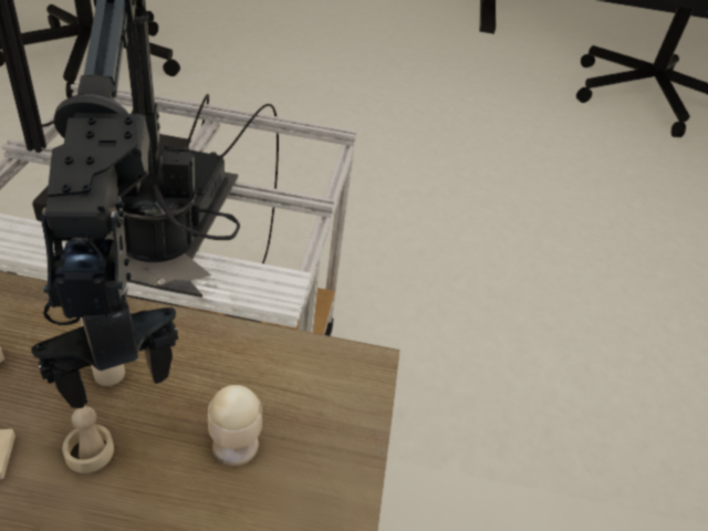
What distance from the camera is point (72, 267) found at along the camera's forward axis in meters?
0.41

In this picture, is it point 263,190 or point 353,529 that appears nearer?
point 353,529

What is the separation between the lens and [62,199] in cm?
39.7

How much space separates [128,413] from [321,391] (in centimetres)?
18.9

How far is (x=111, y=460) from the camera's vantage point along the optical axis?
58.0 cm

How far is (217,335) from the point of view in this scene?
70.6 cm

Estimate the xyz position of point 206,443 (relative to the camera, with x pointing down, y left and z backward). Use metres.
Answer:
(0.166, 0.138, -0.605)

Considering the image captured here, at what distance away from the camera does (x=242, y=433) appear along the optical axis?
555 mm

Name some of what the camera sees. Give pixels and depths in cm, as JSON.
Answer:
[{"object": "wooden ring", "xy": [71, 462], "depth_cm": 55.9}, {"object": "wooden egg cup", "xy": [232, 453], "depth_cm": 58.9}, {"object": "wooden ball", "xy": [238, 414], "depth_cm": 54.7}]

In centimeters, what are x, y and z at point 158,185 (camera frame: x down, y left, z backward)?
(-9.7, 23.6, -77.9)

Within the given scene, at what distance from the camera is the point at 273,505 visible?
566 millimetres

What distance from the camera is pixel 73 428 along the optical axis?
0.60 meters

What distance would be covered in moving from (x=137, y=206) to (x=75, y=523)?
1.157ft

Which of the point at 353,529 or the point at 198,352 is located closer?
the point at 353,529

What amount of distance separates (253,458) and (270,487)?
33 millimetres

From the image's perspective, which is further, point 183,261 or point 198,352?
point 183,261

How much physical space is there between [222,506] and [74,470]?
0.14 m

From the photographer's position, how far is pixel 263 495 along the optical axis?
572mm
